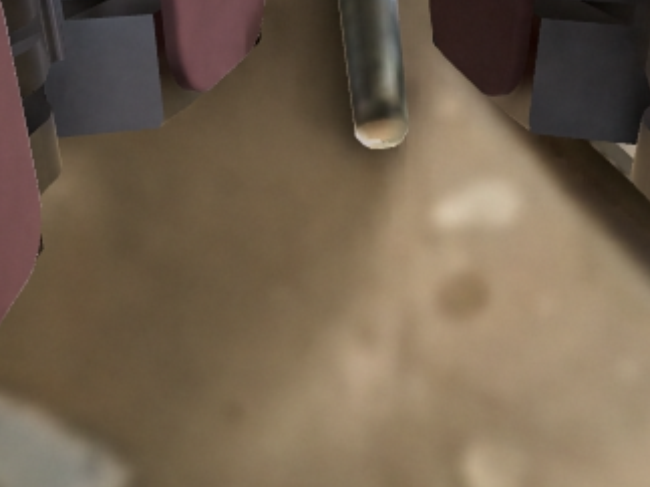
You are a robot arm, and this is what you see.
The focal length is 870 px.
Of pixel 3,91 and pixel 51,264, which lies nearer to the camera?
Pixel 3,91

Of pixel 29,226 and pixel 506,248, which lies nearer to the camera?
Pixel 29,226

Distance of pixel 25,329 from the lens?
Roughly 16 cm

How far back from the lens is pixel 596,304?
Roughly 16 cm

